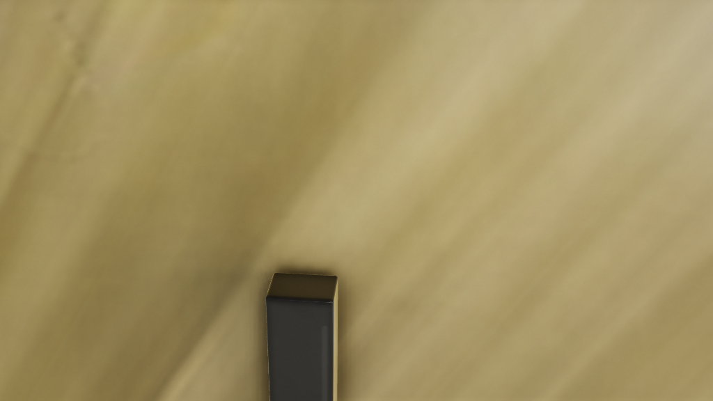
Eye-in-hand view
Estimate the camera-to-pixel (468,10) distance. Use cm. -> That's 11.8 cm.
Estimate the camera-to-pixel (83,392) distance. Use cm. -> That's 15.3 cm.
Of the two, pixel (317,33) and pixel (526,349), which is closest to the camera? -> Pixel (317,33) is closer.
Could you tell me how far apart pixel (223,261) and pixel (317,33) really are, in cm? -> About 4.3 cm apart.
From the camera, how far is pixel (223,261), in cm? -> 13.9 cm, roughly.
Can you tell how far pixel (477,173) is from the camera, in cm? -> Its depth is about 12.8 cm.
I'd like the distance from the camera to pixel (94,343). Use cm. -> Close to 14.8 cm.
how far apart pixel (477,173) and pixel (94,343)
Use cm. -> roughly 7.7 cm
